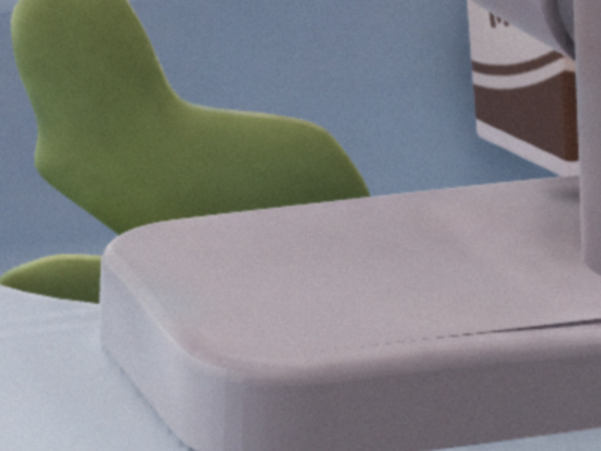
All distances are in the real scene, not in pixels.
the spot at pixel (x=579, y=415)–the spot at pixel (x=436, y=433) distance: 0.016 m
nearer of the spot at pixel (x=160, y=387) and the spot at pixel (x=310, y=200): the spot at pixel (x=160, y=387)
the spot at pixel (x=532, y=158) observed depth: 0.549 m
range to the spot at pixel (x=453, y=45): 0.595 m
